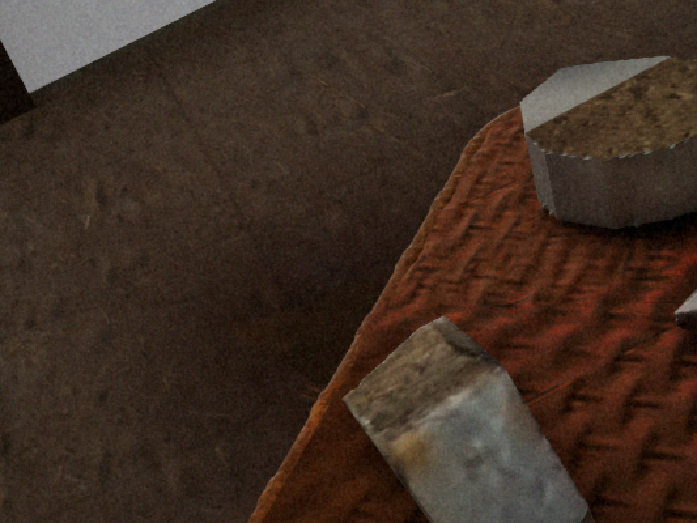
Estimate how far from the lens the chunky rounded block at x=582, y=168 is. 33.9 centimeters
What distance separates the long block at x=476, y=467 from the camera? 23.9 centimeters
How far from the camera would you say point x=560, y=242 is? 35.3 centimeters
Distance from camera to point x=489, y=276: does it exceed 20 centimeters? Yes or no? yes
